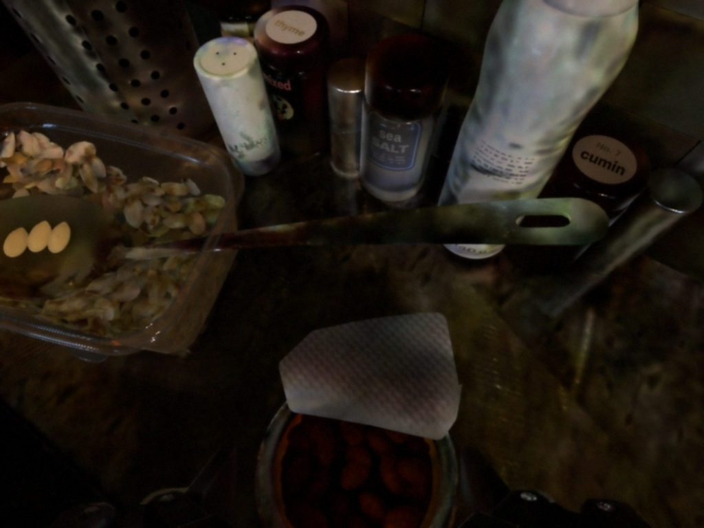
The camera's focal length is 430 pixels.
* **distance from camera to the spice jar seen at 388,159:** 26.7 centimeters
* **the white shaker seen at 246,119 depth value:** 27.0 centimeters
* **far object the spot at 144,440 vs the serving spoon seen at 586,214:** The spot at 144,440
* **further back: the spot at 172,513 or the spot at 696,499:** The spot at 696,499
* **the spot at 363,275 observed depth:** 28.4 centimeters
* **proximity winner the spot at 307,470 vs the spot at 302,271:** The spot at 307,470
